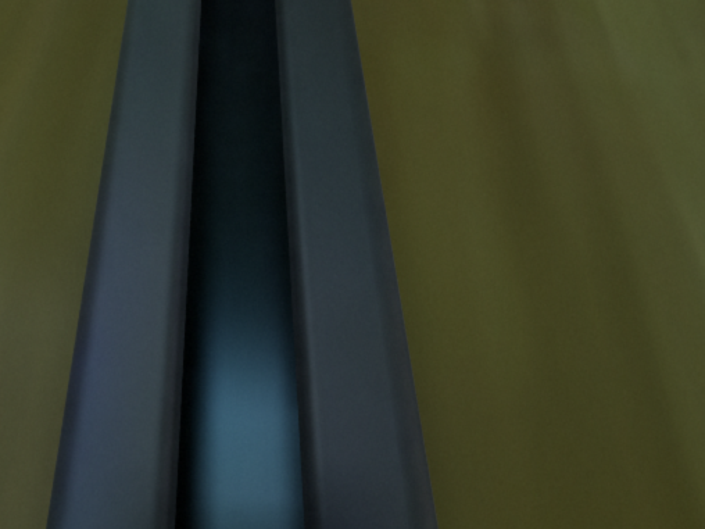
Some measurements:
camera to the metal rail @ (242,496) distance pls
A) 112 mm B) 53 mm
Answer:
A
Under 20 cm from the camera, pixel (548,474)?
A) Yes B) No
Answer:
A
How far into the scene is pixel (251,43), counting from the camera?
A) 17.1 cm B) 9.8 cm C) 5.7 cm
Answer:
A
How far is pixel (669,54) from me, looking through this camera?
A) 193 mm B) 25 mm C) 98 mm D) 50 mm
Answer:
A
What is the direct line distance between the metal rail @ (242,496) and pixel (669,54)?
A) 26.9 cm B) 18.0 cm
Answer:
B
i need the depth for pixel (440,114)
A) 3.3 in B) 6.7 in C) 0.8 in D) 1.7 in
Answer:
B
